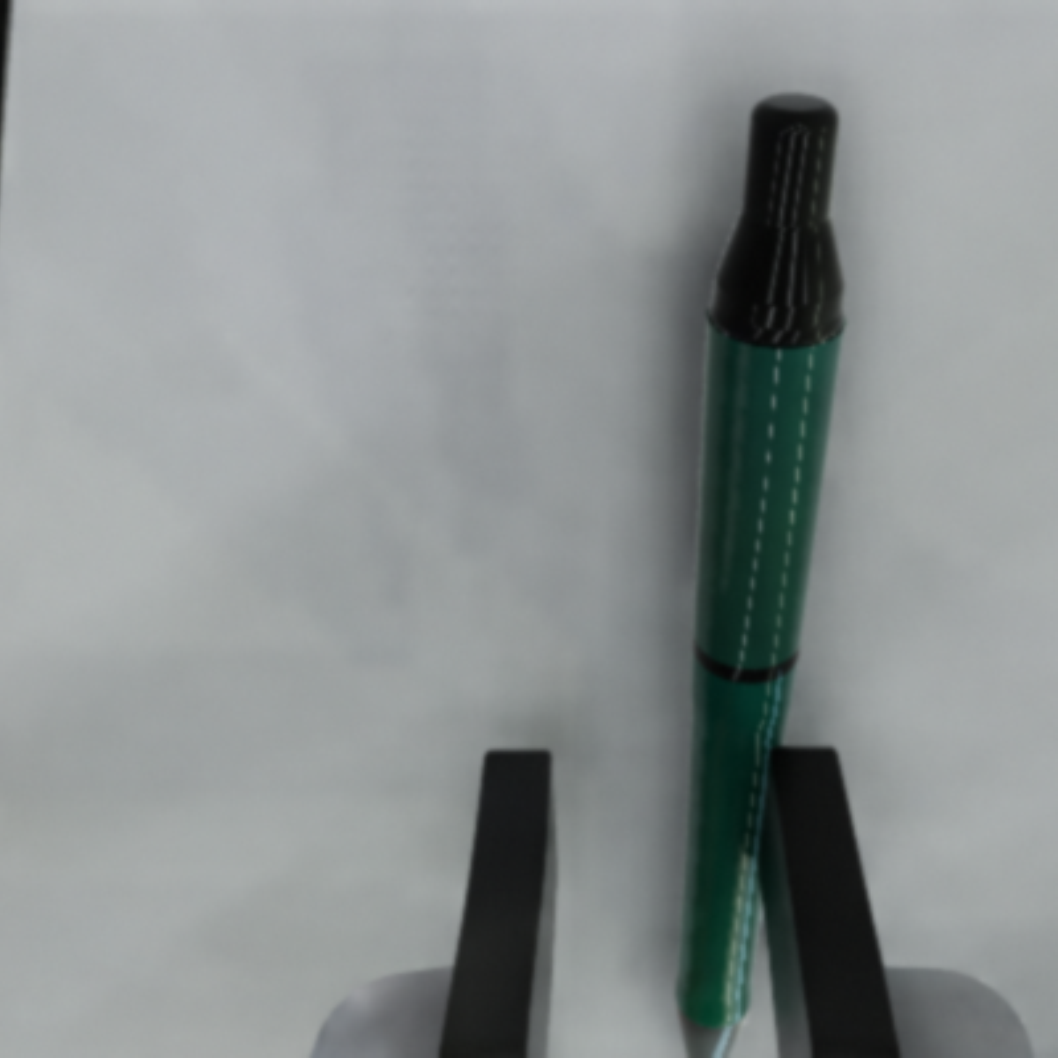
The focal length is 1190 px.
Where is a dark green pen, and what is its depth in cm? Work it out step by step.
Position in the image: (755, 551)
Endpoints: (703, 385), (835, 391)
Size in pixels = √((835 - 703)² + (391 - 385)²) = 132 px
Physical size ≈ 1.1 cm
Depth = focal length · physical size / size in pixels = 1190 · 1.1 / 132 = 9.9 cm
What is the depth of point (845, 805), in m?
0.119
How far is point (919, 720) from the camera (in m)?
0.141
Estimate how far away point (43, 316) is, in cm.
11.4
